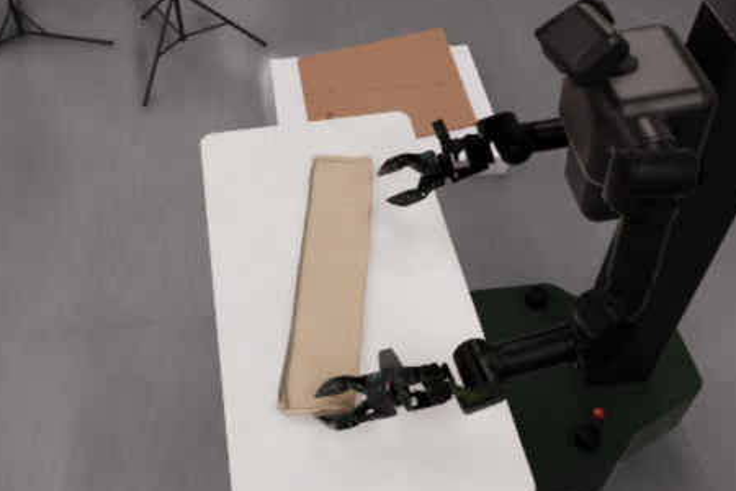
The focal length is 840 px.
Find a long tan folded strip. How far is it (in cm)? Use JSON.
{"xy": [347, 202], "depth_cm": 218.2}
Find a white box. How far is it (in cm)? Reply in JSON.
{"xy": [295, 110], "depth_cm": 350.0}
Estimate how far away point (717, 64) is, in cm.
153.8
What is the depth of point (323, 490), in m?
1.68
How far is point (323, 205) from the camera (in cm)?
218.0
